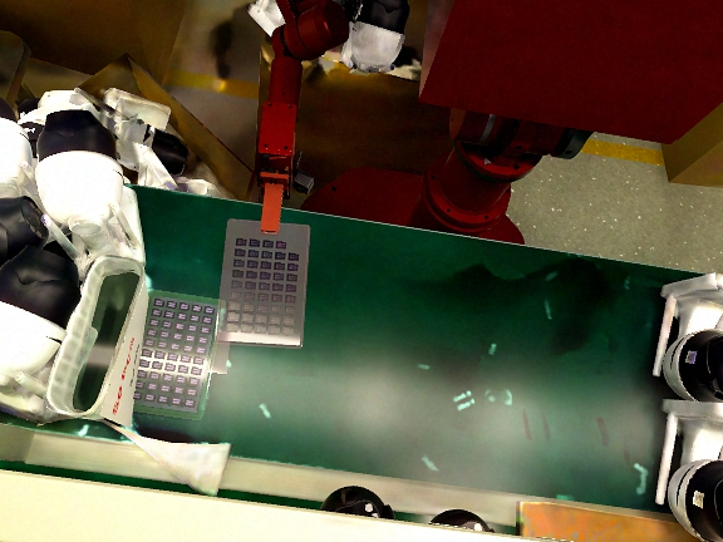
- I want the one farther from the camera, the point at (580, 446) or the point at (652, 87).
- Probably the point at (580, 446).
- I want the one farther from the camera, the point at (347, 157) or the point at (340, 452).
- Probably the point at (347, 157).
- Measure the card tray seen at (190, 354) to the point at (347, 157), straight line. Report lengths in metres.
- Around 0.824 metres, point to point.
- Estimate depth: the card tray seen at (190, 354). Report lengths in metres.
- Roughly 0.811 metres.
